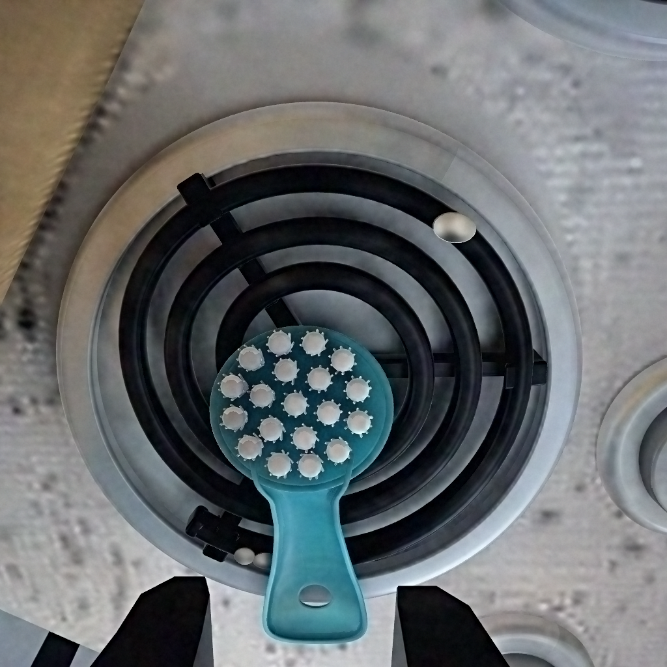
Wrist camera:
### Nearer to camera: the teal brush @ column 279, row 411, or pixel column 2, row 619?
a) pixel column 2, row 619 b) the teal brush @ column 279, row 411
b)

### Report the depth value at pixel column 142, row 136.
a) 18 centimetres b) 4 centimetres c) 9 centimetres d) 2 centimetres
a)

### Which is farther from the spot the photo was taken from, pixel column 658, row 561 or pixel column 142, row 368?
a) pixel column 658, row 561 b) pixel column 142, row 368
a)

### Tell me how far into the scene pixel column 152, row 438 sits, measured from the camera.
a) 18 centimetres b) 9 centimetres c) 5 centimetres
a)

### In terms of depth, which comes first from the camera: pixel column 137, row 269 or pixel column 47, row 395?
a) pixel column 137, row 269 b) pixel column 47, row 395
a)

